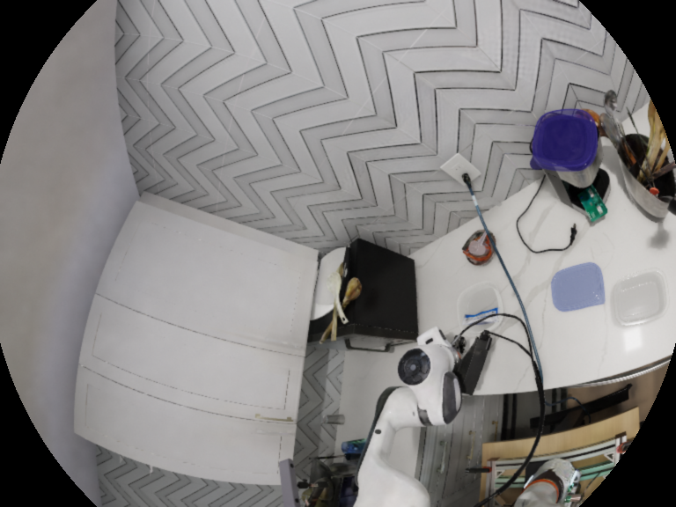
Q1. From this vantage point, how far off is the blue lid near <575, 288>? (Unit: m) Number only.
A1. 0.411

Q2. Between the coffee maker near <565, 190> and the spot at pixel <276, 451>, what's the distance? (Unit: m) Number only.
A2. 1.303

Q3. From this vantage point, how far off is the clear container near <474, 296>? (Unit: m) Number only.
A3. 0.730

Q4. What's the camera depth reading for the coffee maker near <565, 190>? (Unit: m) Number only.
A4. 0.410

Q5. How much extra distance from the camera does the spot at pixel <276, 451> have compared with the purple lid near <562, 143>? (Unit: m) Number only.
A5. 0.388

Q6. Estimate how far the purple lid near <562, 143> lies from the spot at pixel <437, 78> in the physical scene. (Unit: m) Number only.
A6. 0.317

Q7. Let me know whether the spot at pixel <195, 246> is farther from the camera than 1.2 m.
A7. no

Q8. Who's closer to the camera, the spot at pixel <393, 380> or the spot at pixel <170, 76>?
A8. spot at pixel <170, 76>

